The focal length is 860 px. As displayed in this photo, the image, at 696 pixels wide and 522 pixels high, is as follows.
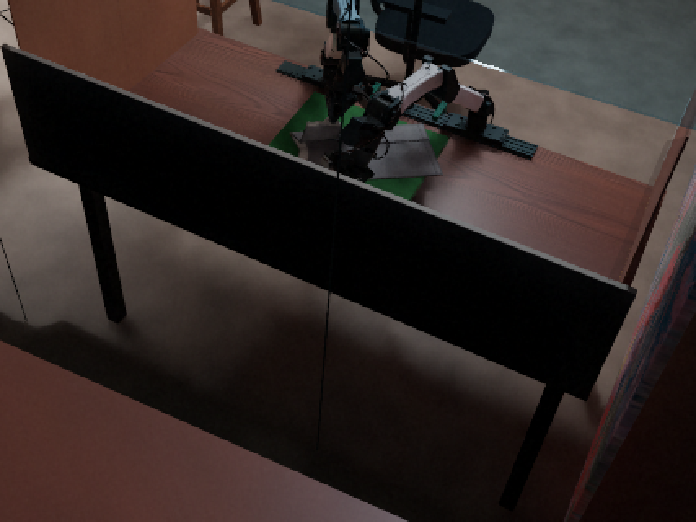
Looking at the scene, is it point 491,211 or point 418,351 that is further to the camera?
point 418,351

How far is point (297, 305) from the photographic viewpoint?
3.18m

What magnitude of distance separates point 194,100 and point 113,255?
58.0 cm

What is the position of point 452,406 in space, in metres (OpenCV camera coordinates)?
(0.353, 0.494, 2.923)

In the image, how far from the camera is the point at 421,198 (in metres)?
2.53

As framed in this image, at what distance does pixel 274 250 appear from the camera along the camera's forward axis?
7.439ft

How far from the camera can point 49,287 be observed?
3.17m

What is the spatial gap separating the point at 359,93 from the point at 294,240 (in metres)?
0.47

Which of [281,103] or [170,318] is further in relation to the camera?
[170,318]

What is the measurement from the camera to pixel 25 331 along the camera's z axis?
3021mm

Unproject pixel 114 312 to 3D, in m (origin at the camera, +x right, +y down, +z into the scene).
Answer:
(-0.818, 0.180, 3.027)

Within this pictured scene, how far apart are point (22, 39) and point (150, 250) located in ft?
3.90

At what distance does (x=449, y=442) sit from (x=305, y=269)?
3.010 ft

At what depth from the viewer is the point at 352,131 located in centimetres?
219.5

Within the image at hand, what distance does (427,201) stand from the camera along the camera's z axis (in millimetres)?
2522

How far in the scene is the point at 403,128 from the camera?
2564mm

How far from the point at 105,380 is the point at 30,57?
3.763ft

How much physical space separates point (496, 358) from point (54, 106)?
4.389 feet

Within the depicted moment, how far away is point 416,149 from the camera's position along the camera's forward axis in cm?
250.7

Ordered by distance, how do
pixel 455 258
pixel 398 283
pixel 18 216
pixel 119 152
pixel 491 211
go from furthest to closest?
pixel 18 216
pixel 491 211
pixel 119 152
pixel 398 283
pixel 455 258

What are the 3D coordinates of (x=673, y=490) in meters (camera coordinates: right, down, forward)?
(1.041, 0.731, 2.761)

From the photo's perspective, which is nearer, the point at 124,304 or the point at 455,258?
the point at 455,258

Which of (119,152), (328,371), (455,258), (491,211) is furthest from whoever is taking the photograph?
(328,371)
